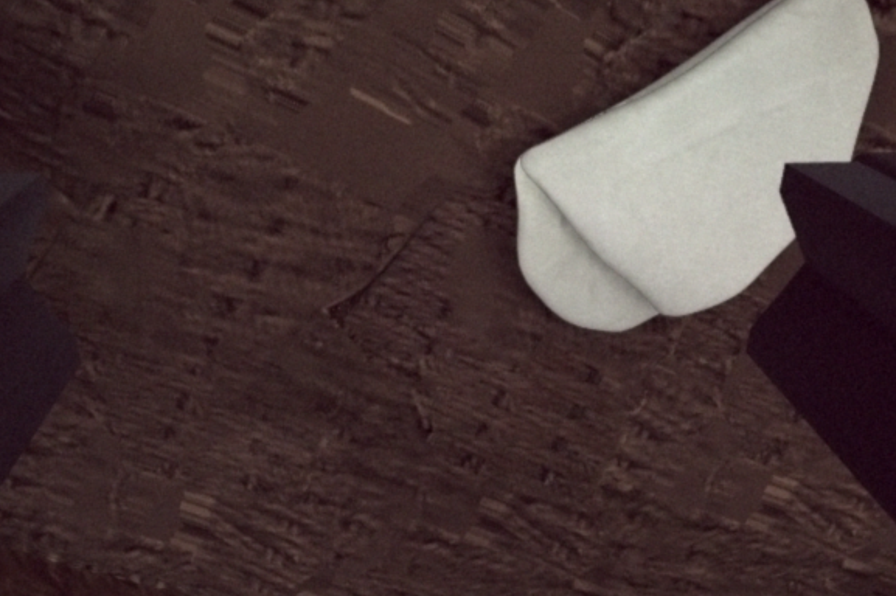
The cream sock located at (680, 232) is at a depth of 22.2 centimetres.
To center on the cream sock located at (680, 232), the arm must translate right.
Looking down the gripper's axis, the fingertips are behind pixel (357, 286) by 12.0 centimetres.
For the TCP to aim directly at pixel (357, 286), the required in-plane correction is 0.9 centimetres left and 5.3 centimetres down.
The up/down move of the end effector in its own frame that lines it up with the cream sock located at (680, 232) is 3.6 centimetres down.
